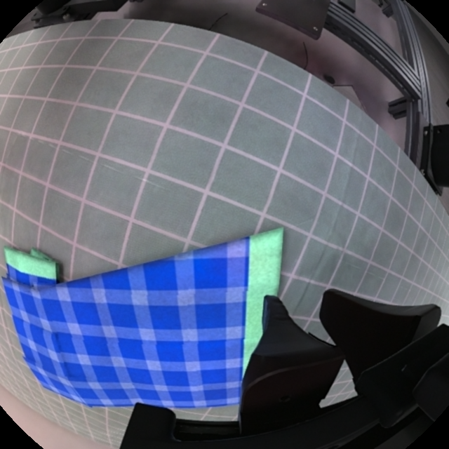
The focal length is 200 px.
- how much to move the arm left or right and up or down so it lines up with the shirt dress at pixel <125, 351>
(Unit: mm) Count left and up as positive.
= (+142, -82)
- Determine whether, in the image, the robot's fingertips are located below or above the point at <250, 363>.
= above
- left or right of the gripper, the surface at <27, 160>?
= left
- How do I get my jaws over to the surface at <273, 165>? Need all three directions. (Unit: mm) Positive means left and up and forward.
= (+5, +89, +53)
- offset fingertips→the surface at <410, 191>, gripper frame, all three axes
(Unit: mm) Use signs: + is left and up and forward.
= (-194, +82, +73)
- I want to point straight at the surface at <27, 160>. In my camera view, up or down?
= up
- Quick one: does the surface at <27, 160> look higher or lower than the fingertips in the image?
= higher
